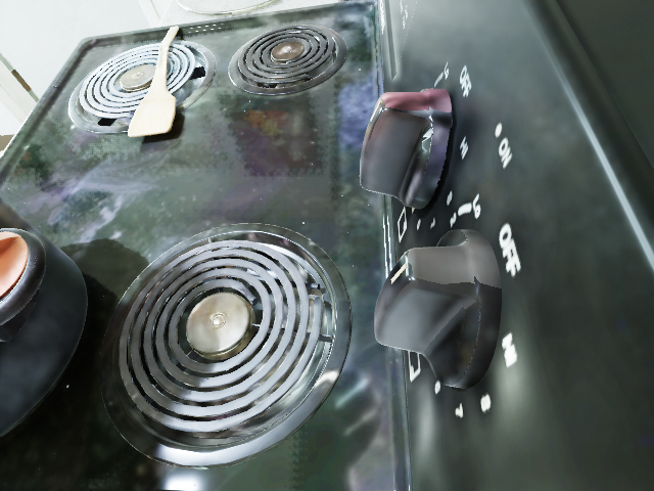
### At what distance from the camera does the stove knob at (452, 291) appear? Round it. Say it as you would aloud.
four inches

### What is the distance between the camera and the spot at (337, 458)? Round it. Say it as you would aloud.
twelve inches

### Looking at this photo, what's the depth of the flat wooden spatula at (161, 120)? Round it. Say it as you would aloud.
twenty-two inches

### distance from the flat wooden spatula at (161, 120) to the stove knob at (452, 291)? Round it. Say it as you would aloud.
twenty-two inches

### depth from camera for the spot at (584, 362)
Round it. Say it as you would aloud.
three inches

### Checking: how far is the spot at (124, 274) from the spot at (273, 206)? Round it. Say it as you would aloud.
seven inches

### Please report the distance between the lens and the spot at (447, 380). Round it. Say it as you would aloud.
five inches

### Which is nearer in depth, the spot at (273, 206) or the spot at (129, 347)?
the spot at (129, 347)

